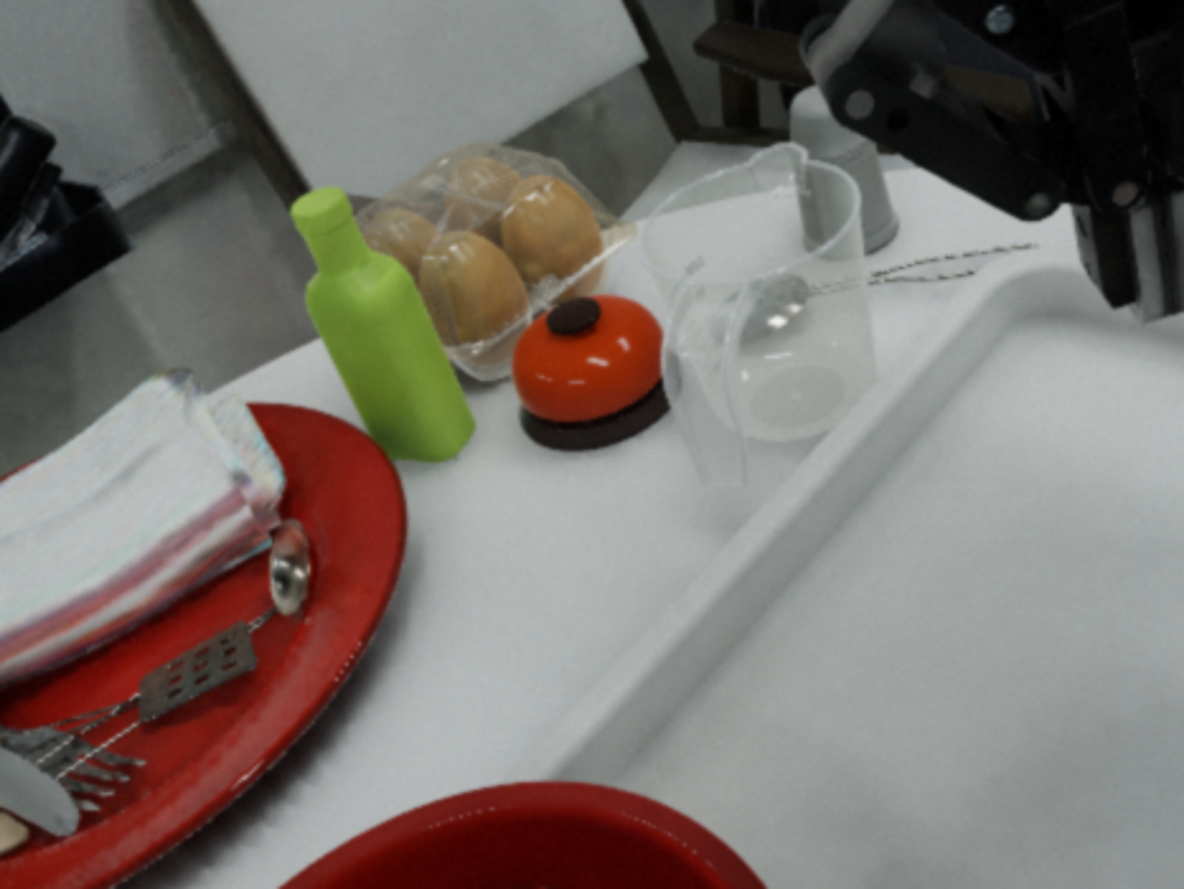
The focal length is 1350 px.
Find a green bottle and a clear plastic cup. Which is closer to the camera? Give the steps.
Green bottle: at (341, 308), depth: about 51.7 cm
Clear plastic cup: at (796, 318), depth: about 47.0 cm
Comparison: 47.0 < 51.7
Closer to the camera: clear plastic cup
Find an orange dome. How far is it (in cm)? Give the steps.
Pixel: (603, 344)
Endpoints: (577, 297), (602, 446)
Size in pixels = sqrt((602 - 577)^2 + (446 - 297)^2) = 151 px
True size: about 6.2 cm
Distance from the camera = focal length * true size / size in pixels = 1350 * 6.2 / 151 = 55.4 cm
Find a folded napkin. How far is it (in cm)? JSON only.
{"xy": [191, 519], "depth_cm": 52.0}
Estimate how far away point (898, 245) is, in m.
0.61
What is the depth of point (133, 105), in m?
1.25
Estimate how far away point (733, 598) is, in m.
0.43
